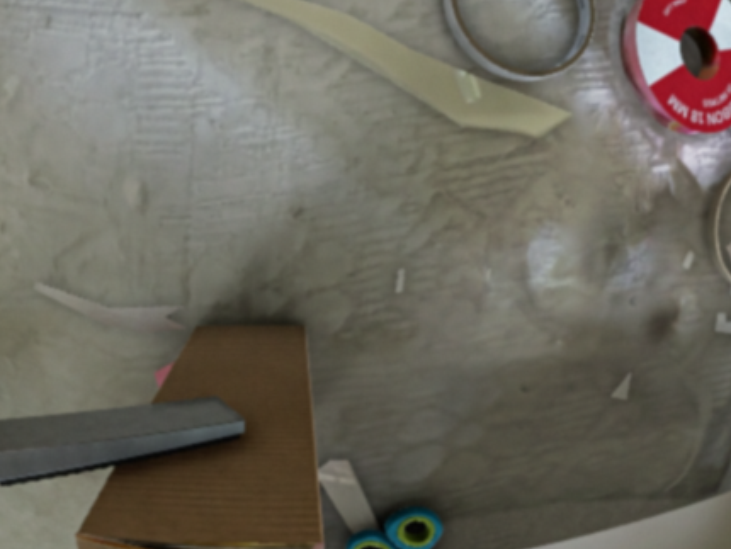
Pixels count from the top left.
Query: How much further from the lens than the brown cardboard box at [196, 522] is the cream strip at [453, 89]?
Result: 16.3 cm
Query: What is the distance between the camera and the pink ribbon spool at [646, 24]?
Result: 27.6 cm
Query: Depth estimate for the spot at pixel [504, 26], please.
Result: 28.7 cm
